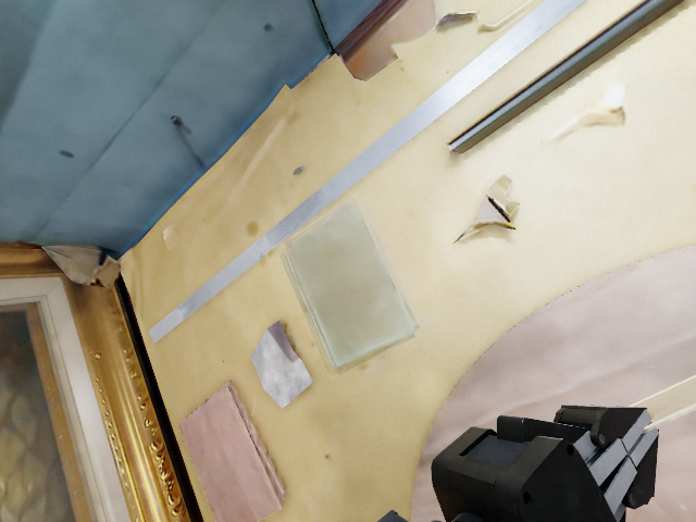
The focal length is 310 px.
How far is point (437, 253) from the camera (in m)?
0.36
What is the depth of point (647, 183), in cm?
28.1
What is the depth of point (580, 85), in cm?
30.5
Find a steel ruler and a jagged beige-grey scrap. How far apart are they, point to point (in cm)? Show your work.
Steel ruler: at (413, 120), depth ≈ 37.3 cm
Jagged beige-grey scrap: at (500, 220), depth ≈ 32.1 cm
Gap in the image plane ≈ 14.9 cm
Depth gap = 37.3 - 32.1 = 5.2 cm
Straight-line distance = √(gap in the image plane² + depth gap²) = √(14.9² + 5.2²) = 15.8 cm
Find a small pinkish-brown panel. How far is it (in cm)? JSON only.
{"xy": [214, 429], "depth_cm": 46.9}
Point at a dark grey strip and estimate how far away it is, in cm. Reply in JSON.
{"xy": [534, 88], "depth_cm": 30.5}
